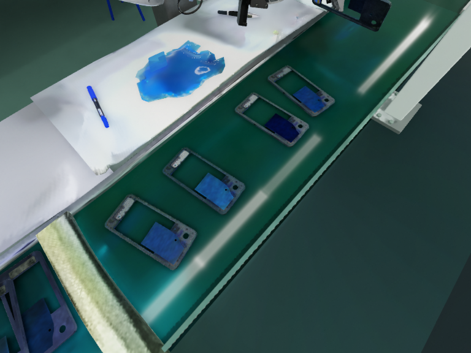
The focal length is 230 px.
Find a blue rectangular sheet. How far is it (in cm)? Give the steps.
Pixel: (172, 249)
Endpoints: (148, 232), (181, 253)
Size in the image = sqrt((181 - 148)^2 + (253 - 232)^2) = 39 px
True size ≈ 7.4 cm
Distance = focal length * true size / size in the image = 230 * 7.4 / 39 = 43.6 cm
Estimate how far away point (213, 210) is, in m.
0.45
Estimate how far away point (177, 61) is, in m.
0.58
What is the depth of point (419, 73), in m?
0.42
